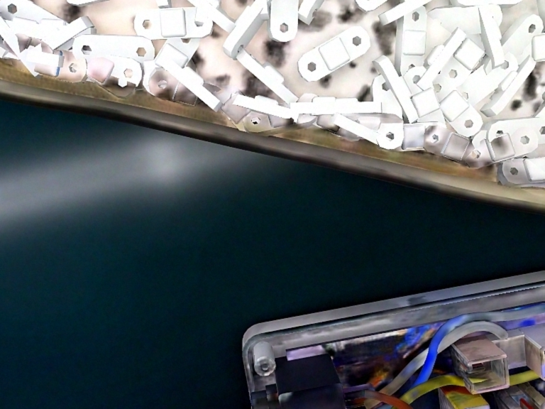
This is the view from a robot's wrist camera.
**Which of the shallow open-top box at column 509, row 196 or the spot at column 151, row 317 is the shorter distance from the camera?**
the shallow open-top box at column 509, row 196

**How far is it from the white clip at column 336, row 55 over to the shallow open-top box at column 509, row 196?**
0.061 metres

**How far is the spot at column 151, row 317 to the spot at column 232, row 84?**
0.084 metres

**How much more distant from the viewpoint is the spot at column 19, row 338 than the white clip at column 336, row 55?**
0.035 metres

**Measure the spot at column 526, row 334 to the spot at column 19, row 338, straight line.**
0.165 metres

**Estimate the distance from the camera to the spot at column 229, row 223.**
0.182 metres

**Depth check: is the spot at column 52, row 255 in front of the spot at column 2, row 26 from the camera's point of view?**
no

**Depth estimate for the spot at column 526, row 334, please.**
0.174 metres

